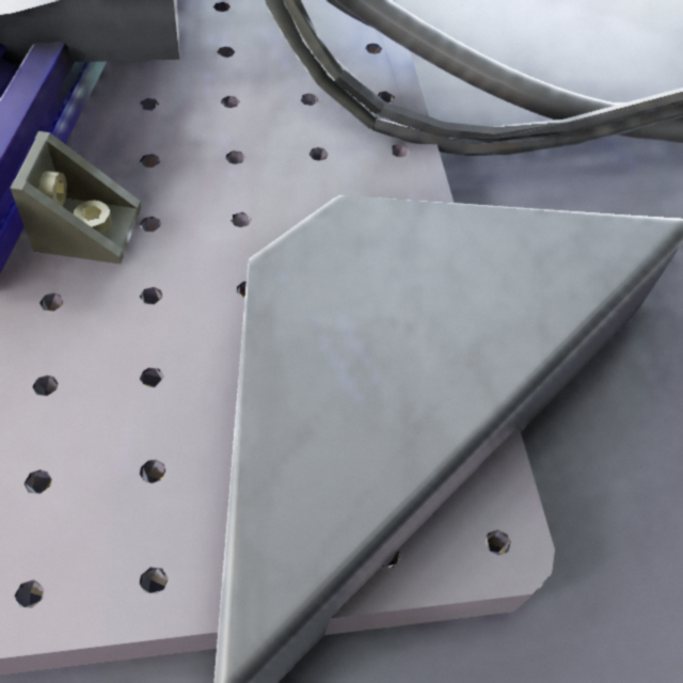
In this picture, how far from the camera is pixel (351,635)? Roughly is fine.
18 centimetres
Measure the straight-line distance from pixel (351,635) to pixel (114,324). Roughly is fine.
10 centimetres
Say how far pixel (102,287) is from pixel (48,364). Roughly is fine.
3 centimetres
What distance is pixel (459,88) from the camera at? Roughly is fine.
29 centimetres
How far off is pixel (459,88) from pixel (258,466)? Roughly is fine.
18 centimetres
Order pixel (114,324) and pixel (287,368) by distance to the camera: which is closest?
pixel (287,368)
From where the camera sits, does pixel (102,287) lie nearer than pixel (258,466)?
nope
What's the camera's distance to pixel (48,364)? Roughly is fine.
20 centimetres
